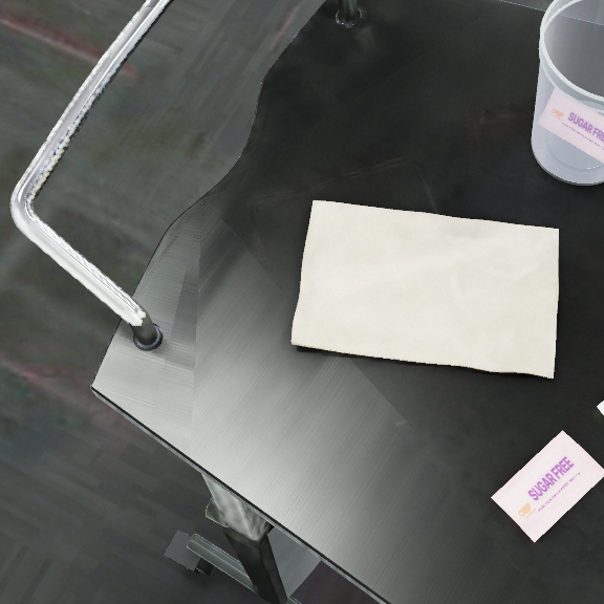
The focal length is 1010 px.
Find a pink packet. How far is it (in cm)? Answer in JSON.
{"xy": [543, 487], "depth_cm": 59.2}
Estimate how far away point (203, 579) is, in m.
1.55
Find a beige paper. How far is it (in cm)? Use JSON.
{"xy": [376, 258], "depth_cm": 66.0}
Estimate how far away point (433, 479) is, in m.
0.60
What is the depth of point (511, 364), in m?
0.62
